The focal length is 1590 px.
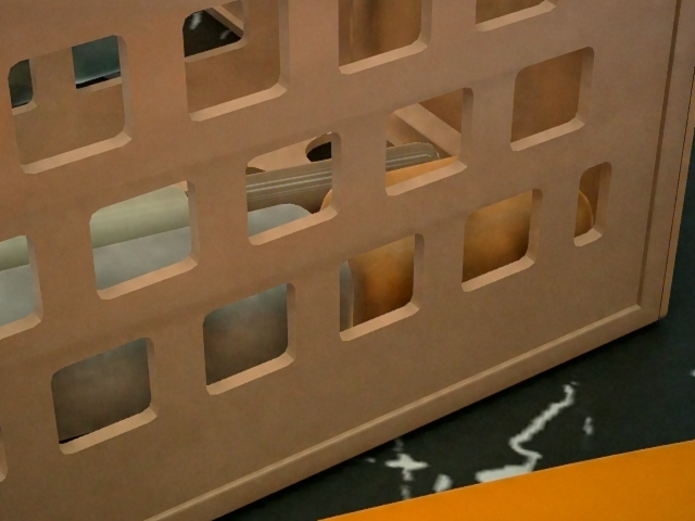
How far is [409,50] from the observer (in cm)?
19.7

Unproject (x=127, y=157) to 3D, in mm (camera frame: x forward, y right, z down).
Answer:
(179, -25, -12)

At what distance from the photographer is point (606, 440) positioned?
23.3 centimetres

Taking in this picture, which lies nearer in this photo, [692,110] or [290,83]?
[290,83]

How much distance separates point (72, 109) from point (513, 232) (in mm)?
82

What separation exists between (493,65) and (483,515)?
0.243ft

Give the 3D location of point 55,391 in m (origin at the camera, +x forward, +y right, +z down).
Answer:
(0.215, -0.039, 0.018)

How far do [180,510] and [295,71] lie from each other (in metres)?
0.063

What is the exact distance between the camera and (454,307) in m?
0.225

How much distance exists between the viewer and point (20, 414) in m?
0.189

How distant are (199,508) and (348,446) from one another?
0.079ft

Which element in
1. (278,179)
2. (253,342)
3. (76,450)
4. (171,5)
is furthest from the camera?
(278,179)

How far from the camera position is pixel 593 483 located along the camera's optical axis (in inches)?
6.05

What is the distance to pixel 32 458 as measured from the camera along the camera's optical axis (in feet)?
0.635

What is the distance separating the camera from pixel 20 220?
6.90 inches

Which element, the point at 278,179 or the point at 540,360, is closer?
the point at 540,360

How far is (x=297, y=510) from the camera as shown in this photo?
0.725 feet

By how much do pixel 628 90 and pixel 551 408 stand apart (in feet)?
0.162

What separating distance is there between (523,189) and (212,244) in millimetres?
50

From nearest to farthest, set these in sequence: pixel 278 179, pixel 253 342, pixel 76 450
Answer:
pixel 76 450, pixel 253 342, pixel 278 179

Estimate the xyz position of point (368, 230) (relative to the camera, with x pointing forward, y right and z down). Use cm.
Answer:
(20.7, 0.3, -0.4)

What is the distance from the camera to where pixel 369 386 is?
0.223 m

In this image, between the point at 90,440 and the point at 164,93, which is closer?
the point at 164,93
